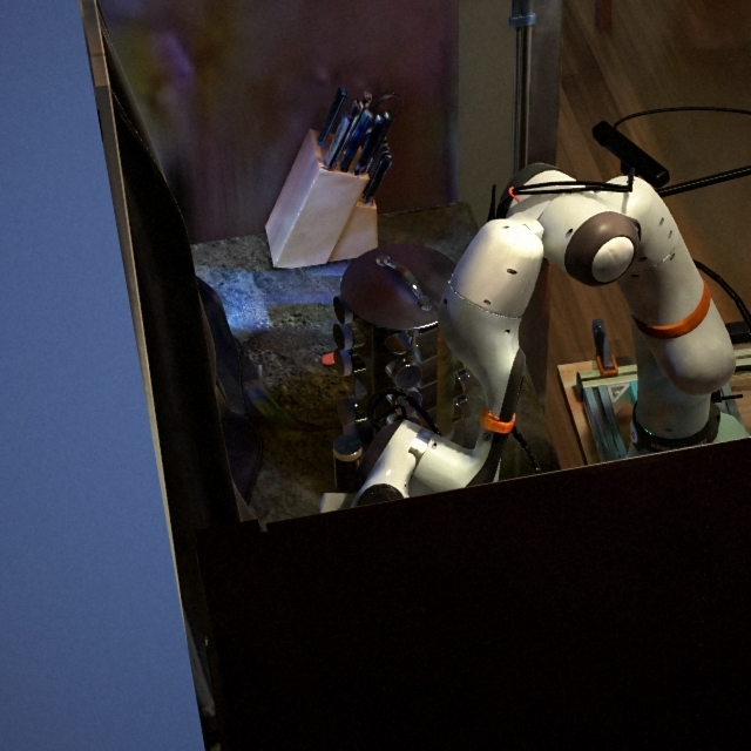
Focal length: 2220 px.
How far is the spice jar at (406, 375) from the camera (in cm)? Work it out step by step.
Physical size ≈ 4.8 cm
Opposite edges: (397, 360), (414, 386)
Size in the image = √((414 − 397)² + (386 − 360)²) = 31 px
Depth = focal length × physical size ÷ size in the image = 2220 × 4.8 ÷ 31 = 343.7 cm
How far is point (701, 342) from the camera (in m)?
3.13
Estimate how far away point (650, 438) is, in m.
3.35
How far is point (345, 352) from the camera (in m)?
3.40
